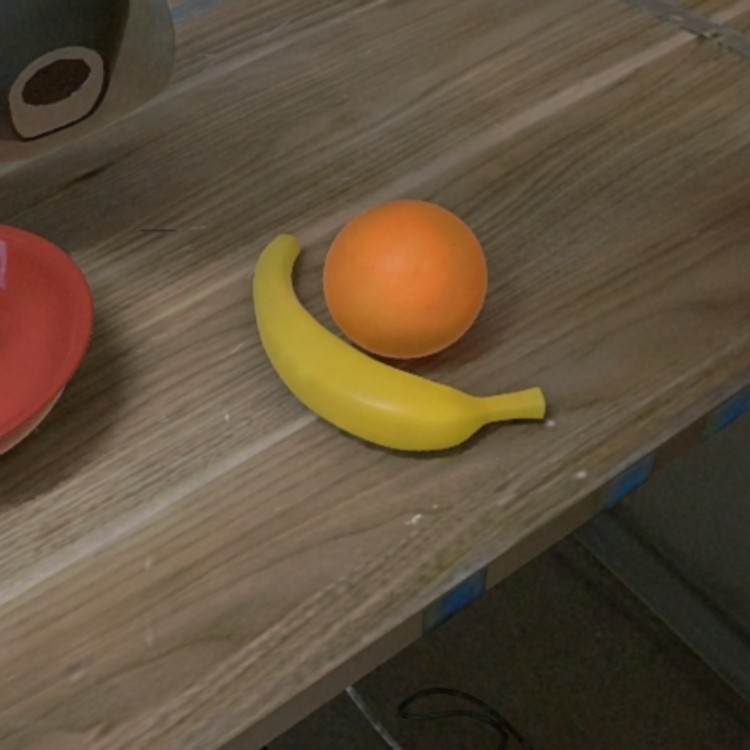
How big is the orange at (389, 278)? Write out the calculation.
Actual span: about 7.6 cm
Edges: (323, 278), (487, 278)
Span in the image = 487 - 323 = 164 px
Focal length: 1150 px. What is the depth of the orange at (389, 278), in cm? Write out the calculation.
Depth = focal length * actual span / span in the image = 1150 * 7.6 / 164 = 53.3 cm
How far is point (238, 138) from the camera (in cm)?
71.2
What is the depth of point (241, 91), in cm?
74.8
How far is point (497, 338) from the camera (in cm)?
57.2
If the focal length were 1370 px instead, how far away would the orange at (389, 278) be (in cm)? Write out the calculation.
Depth = focal length * actual span / span in the image = 1370 * 7.6 / 164 = 63.5 cm
